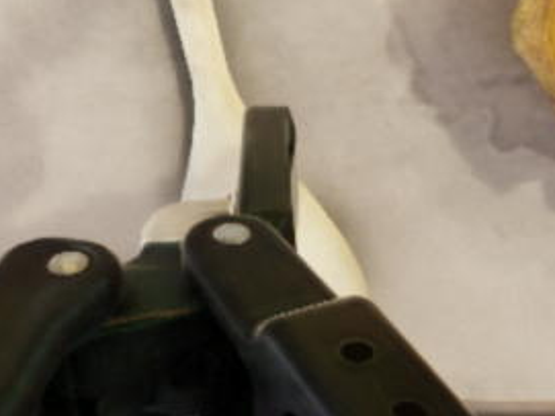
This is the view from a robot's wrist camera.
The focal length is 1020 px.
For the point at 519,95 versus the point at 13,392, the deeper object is the point at 519,95.
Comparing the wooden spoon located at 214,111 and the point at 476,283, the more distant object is the point at 476,283.
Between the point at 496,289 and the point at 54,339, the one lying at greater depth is the point at 496,289.
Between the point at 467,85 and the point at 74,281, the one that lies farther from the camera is the point at 467,85.
